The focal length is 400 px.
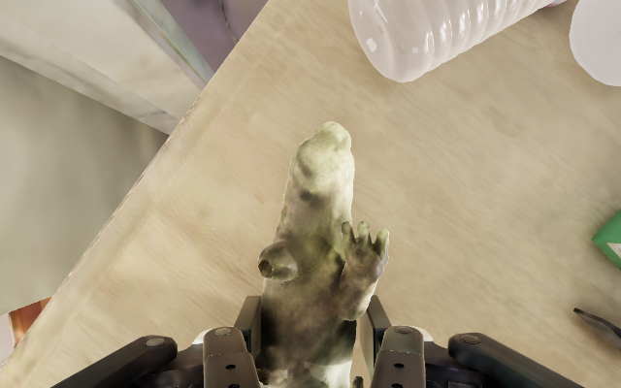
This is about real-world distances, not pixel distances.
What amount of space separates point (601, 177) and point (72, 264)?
1.929 ft

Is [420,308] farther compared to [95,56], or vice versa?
[95,56]

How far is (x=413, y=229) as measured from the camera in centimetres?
22.5

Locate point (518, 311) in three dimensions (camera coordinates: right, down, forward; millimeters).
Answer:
(117, 66, 226)

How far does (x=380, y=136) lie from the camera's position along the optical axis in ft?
0.74

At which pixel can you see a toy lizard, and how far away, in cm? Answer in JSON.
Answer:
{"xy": [310, 278], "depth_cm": 14.2}

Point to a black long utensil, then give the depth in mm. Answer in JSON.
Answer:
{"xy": [607, 328], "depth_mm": 203}

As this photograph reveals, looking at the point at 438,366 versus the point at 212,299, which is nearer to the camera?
the point at 438,366

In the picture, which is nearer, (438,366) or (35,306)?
(438,366)

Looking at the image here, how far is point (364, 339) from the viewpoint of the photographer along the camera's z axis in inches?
6.06

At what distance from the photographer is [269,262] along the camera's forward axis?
0.437 ft

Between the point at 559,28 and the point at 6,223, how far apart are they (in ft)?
1.74

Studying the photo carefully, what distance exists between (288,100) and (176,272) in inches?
4.51

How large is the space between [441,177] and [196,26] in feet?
3.54

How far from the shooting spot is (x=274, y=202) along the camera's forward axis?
22.4 centimetres

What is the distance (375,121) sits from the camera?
0.23 m

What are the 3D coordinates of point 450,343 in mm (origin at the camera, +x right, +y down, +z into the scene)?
(40, 43, 116)

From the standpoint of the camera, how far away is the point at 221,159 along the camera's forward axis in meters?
0.22

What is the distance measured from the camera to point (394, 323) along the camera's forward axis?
0.735 feet
